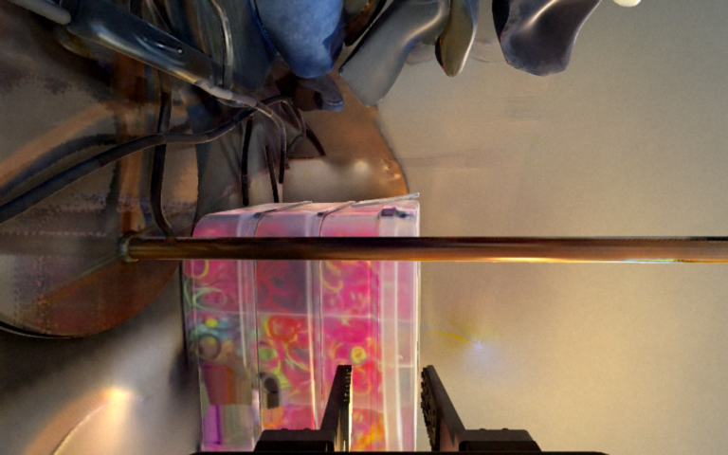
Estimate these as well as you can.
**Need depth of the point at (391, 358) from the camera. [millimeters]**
about 237 millimetres

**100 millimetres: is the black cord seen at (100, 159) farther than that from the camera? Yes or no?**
yes

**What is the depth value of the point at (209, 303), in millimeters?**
about 253 millimetres

